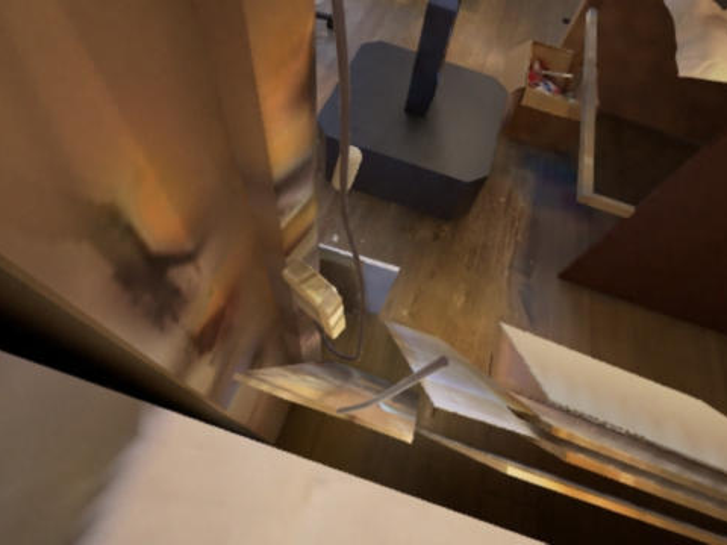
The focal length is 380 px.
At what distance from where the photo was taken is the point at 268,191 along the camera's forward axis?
0.306 m

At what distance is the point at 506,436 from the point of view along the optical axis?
3.471ft

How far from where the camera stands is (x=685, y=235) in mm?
996

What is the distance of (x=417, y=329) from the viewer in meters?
1.191

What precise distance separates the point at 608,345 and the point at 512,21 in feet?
6.419

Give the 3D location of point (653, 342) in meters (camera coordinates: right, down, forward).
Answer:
(1.001, 0.242, 1.243)

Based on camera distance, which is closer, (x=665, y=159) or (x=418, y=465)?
(x=418, y=465)

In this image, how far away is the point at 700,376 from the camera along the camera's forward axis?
1.200 m

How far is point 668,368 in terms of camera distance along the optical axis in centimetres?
120.3

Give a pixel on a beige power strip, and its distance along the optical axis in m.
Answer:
(318, 298), 0.391 m

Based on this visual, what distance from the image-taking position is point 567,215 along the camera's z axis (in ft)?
4.863

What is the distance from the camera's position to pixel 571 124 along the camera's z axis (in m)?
1.542

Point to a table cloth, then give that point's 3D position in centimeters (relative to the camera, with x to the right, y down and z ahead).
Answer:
[695,55], at (51.7, -33.8, 55.6)

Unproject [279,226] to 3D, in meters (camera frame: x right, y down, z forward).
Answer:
(-0.075, -0.042, 0.346)

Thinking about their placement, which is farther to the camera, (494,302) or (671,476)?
(494,302)

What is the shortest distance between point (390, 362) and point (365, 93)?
37.09 inches

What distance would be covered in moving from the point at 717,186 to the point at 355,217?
101.9 cm

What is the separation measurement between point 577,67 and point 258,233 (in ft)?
6.285

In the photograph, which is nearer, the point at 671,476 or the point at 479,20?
the point at 671,476
